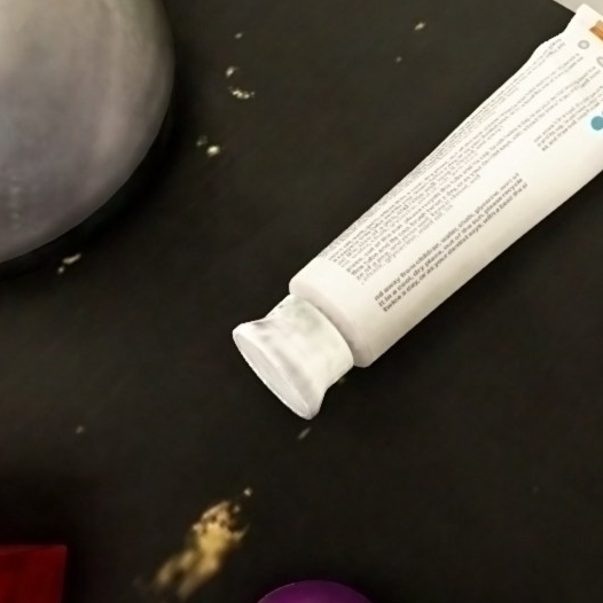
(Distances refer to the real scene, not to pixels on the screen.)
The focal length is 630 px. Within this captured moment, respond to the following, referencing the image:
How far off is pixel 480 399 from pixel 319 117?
0.111 metres

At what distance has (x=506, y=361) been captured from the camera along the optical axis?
7.72 inches

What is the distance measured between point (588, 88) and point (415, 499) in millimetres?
146

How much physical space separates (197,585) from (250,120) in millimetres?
150

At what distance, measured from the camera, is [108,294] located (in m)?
0.203

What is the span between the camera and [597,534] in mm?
181

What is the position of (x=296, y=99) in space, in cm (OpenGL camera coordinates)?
(-0.2, 7.3, -22.6)

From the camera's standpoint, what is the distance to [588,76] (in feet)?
0.699

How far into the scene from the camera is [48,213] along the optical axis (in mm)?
176

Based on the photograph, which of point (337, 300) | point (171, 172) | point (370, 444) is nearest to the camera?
point (337, 300)

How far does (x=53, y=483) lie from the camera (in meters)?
0.185

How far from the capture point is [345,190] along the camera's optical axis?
214 mm

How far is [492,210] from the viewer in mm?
182

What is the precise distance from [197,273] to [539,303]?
0.110 meters

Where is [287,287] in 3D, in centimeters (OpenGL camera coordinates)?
(-0.5, 0.5, -20.4)

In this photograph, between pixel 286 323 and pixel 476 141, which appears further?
pixel 476 141
